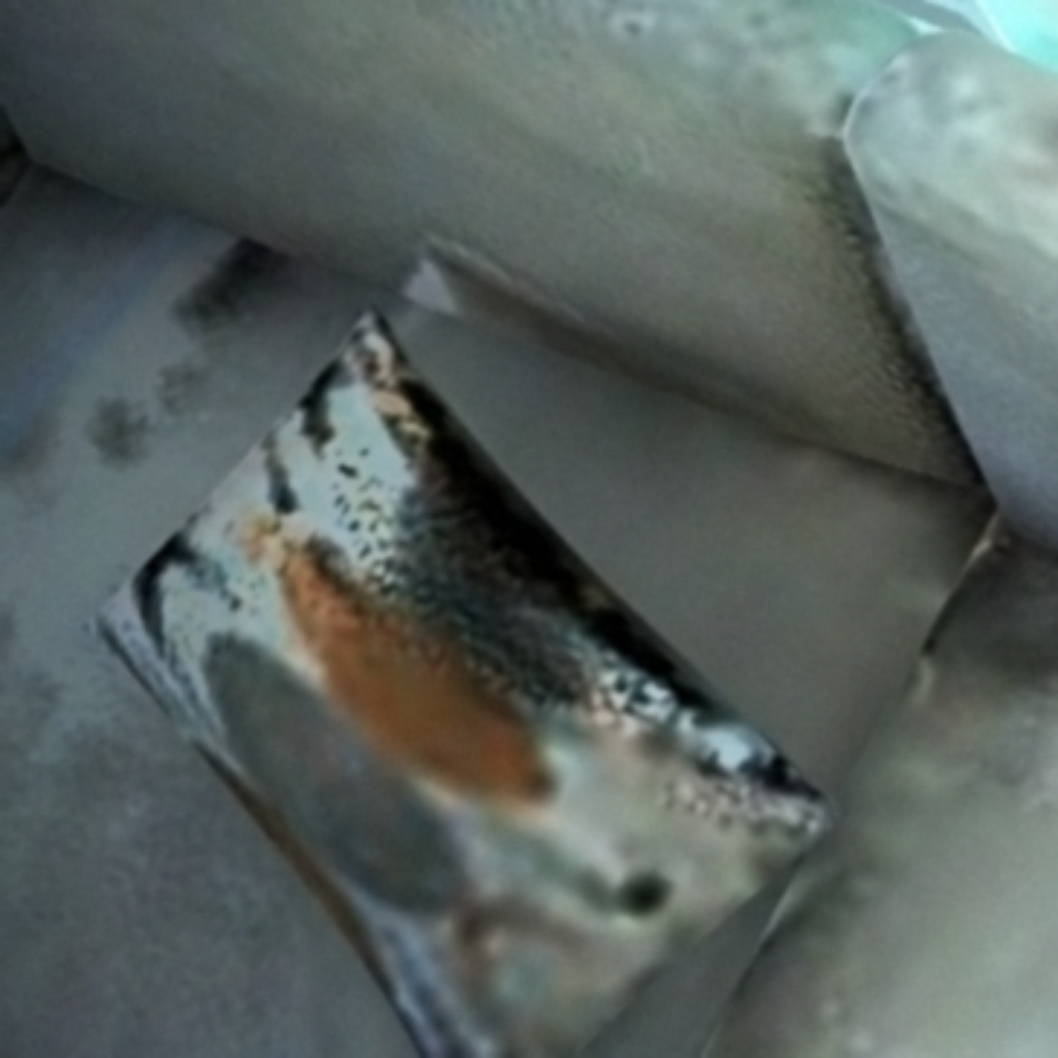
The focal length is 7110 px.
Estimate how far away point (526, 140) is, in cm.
430.5
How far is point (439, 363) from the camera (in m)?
4.572
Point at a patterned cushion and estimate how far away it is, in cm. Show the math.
Position in the image: (465, 763)
Opposite edges: (287, 862), (596, 572)
Apparent span = √((596 - 287)² + (862 - 572)²) = 424 px
Real span ≈ 25.8 cm
Distance from the camera = focal length × real span / apparent span = 7110 × 25.8 / 424 = 432.6 cm
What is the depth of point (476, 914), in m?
4.225
